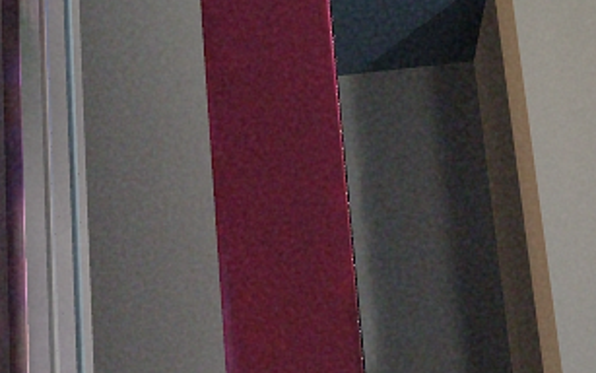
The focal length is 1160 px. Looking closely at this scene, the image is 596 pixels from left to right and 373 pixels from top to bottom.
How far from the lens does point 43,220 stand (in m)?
1.11

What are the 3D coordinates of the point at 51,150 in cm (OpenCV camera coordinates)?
(-24.4, -3.5, 114.0)

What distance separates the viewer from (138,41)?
176.8 cm

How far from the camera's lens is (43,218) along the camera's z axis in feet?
3.63

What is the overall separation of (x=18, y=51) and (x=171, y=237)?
83.0 centimetres

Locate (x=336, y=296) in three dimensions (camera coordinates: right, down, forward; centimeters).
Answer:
(1.7, 4.7, 49.5)

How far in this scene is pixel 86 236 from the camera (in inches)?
50.26

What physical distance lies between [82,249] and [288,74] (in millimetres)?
774

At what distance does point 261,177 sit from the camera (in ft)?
1.68

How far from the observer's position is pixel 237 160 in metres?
0.51

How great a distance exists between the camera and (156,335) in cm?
165.6

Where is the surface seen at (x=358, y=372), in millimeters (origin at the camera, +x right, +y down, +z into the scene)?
(25, 78, 486)

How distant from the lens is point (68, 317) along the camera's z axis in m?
1.16

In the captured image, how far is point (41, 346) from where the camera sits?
105.2cm
